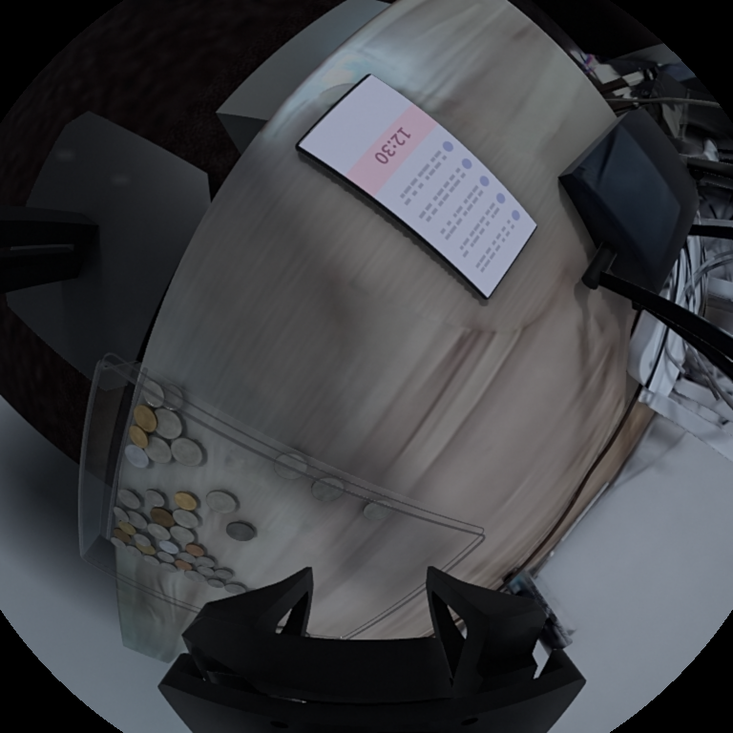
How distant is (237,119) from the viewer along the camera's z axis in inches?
8.28

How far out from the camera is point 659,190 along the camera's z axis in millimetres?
138

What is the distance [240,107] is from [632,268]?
1.248ft

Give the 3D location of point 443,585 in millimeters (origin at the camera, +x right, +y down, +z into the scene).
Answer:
(32, 90, 100)

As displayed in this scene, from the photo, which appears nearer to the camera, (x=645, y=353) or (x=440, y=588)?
(x=440, y=588)

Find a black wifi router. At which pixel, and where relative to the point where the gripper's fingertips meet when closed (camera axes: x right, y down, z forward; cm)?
(632, 201), offset (20.4, -23.6, 1.6)

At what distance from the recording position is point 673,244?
150 mm

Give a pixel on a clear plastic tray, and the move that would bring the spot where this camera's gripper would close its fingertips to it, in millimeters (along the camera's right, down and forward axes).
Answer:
(350, 570), offset (-18, 99, 132)

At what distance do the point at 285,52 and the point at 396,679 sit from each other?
0.424 metres

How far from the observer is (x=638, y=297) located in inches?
5.75

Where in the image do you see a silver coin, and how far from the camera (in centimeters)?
[166,422], 17.2 centimeters

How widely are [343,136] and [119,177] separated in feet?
2.327

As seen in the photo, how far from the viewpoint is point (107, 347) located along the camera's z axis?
1.848 ft

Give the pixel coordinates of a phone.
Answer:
(424, 171)

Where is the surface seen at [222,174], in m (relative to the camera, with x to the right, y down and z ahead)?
(-0.425, -0.569, 0.700)

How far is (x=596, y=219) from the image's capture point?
0.166 m

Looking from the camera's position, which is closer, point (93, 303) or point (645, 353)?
point (645, 353)

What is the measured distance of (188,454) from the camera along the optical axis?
0.183 m

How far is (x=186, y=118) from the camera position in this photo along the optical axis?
1.964 ft

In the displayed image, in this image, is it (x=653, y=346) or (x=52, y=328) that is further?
(x=52, y=328)

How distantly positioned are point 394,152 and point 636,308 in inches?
9.84
